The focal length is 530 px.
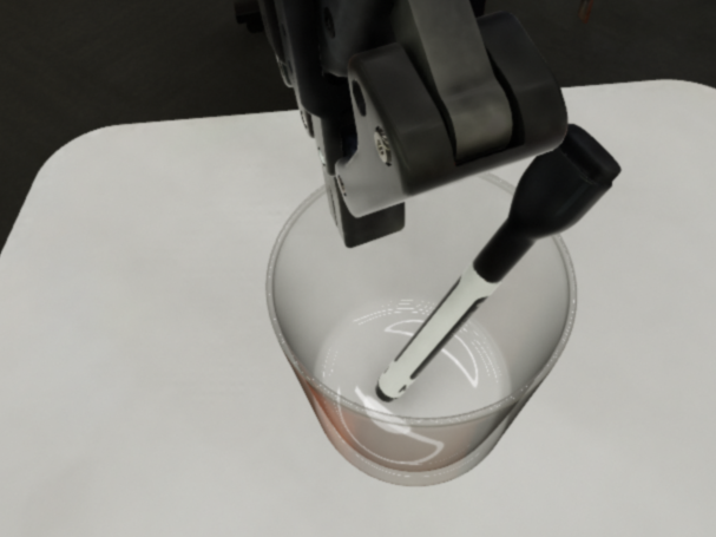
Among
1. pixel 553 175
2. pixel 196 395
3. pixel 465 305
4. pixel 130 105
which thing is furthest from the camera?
pixel 130 105

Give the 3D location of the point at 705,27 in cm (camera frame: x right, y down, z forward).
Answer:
(85.4, -59.7, 130.3)

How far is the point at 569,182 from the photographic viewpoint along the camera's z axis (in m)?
0.129

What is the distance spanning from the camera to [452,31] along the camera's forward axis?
7.5 centimetres

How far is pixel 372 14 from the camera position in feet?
0.267

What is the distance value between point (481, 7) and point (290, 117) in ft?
1.254

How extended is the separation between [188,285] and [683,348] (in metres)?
0.217

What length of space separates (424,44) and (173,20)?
5.379ft

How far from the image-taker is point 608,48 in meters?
1.284

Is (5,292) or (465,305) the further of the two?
(5,292)

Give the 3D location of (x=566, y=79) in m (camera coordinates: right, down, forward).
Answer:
(0.485, -0.445, 1.235)

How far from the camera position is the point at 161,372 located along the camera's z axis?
23.1 cm

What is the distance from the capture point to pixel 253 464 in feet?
0.683

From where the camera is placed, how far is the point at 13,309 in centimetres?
25.3

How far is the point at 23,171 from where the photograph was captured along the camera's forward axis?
118.8 cm

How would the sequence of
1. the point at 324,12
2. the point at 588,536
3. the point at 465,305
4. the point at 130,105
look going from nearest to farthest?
the point at 324,12 → the point at 465,305 → the point at 588,536 → the point at 130,105

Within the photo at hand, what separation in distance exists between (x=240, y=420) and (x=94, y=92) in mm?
1366

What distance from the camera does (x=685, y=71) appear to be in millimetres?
1224

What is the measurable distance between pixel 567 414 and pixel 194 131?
9.69 inches

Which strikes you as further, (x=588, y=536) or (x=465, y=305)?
(x=588, y=536)

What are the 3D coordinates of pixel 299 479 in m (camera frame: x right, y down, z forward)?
(-0.023, 0.078, 0.204)

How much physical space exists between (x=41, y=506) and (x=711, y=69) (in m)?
1.486
